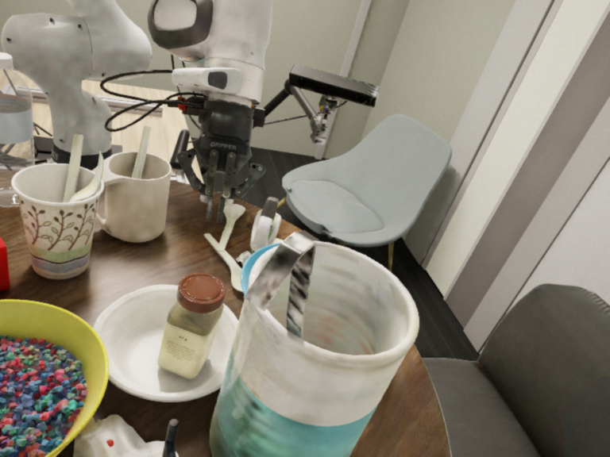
- the spot at (218, 144) depth from viewpoint: 0.678 m
- depth at the white cup at (147, 200): 0.594 m
- 3D dist the patterned paper cup at (38, 193) to the gray chair at (391, 167): 2.207 m
